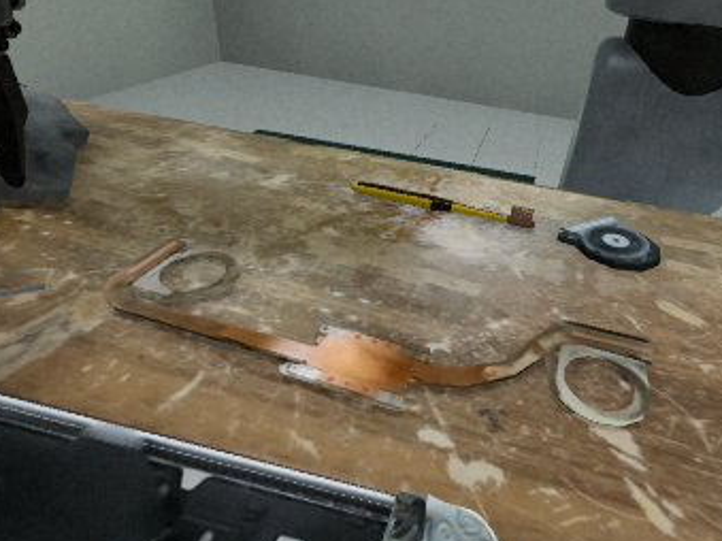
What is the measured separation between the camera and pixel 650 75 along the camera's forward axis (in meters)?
0.397

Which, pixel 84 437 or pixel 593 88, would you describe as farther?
pixel 593 88

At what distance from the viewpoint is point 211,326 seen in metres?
0.247

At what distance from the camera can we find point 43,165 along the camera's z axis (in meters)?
0.357

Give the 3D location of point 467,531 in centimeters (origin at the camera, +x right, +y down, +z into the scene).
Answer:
(3.6, 8.1, 15.5)

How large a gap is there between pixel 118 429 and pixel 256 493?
0.057m

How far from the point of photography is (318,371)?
8.71 inches

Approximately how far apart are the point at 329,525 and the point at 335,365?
0.241ft

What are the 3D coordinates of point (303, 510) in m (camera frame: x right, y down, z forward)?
(-0.015, 0.075, 0.165)

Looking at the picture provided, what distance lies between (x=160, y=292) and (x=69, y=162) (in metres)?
0.168

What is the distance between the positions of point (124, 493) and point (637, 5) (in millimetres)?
479

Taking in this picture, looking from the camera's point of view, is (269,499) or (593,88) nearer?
(269,499)

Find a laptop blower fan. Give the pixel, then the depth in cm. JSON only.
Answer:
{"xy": [614, 239], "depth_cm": 30.3}

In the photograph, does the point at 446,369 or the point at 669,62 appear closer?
the point at 446,369

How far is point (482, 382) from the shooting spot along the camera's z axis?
21.4 centimetres

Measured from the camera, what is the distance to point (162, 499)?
171 mm

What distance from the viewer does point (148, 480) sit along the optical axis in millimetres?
177

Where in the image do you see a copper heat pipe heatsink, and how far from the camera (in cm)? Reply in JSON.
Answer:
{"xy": [401, 363], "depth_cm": 22.4}

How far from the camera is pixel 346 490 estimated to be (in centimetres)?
16.7
